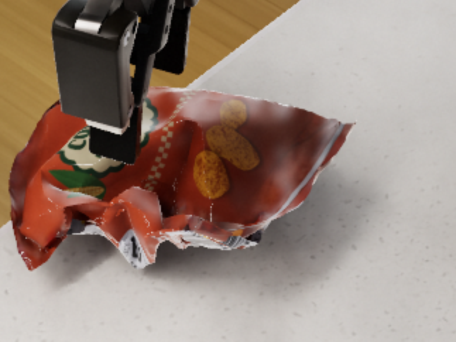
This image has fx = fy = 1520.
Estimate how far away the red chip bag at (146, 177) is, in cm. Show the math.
Physical size ≈ 14.2 cm
Edge pixels: (8, 179), (317, 175)
Size in pixels = √((317 - 8)² + (179 - 175)²) = 309 px
Depth = focal length × physical size / size in pixels = 1520 × 14.2 / 309 = 69.9 cm
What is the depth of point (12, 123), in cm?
196.9
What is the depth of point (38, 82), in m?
2.029
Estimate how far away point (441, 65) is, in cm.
80.5
